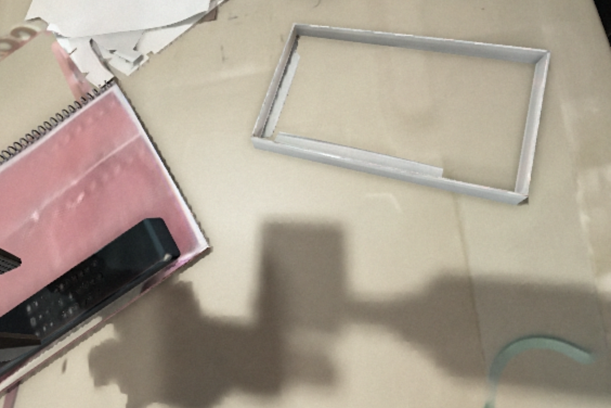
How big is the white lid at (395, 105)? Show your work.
Real size ≈ 23.3 cm
Endpoints: (270, 85), (538, 128)
Size in the image = sqrt((538 - 270)^2 + (128 - 85)^2) = 271 px
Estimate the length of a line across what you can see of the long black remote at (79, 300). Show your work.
Real size ≈ 4.6 cm
Endpoints: (62, 274), (90, 316)
Size in the image = sqrt((90 - 62)^2 + (316 - 274)^2) = 50 px
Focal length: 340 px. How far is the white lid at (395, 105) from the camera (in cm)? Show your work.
Depth = focal length * real size / size in the image = 340 * 23.3 / 271 = 29.2 cm
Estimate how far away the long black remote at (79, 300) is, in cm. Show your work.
Depth = focal length * real size / size in the image = 340 * 4.6 / 50 = 31.3 cm
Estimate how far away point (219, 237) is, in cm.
30.9
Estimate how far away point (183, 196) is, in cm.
32.9
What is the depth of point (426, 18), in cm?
33.1
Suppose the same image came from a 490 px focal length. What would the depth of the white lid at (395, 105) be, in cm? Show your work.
Depth = focal length * real size / size in the image = 490 * 23.3 / 271 = 42.1 cm
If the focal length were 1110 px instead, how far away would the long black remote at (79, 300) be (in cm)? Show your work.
Depth = focal length * real size / size in the image = 1110 * 4.6 / 50 = 102.1 cm
